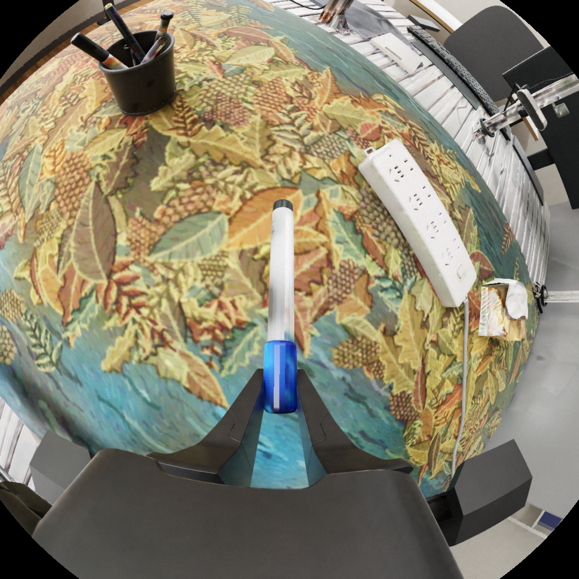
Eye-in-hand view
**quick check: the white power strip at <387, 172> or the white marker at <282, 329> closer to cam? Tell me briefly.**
Should be the white marker.

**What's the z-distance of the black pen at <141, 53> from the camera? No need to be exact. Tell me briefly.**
About 14 cm.

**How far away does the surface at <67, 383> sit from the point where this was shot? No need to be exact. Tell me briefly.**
17 cm, roughly.

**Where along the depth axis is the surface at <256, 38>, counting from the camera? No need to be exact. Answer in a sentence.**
It's about 24 cm away.

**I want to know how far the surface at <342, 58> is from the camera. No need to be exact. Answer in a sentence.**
That's 28 cm.

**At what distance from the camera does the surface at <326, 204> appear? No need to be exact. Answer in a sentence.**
The camera is 26 cm from the surface at <326, 204>.

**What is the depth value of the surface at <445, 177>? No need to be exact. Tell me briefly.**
32 cm or so.

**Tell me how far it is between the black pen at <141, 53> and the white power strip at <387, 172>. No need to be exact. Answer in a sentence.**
I'd say 32 cm.

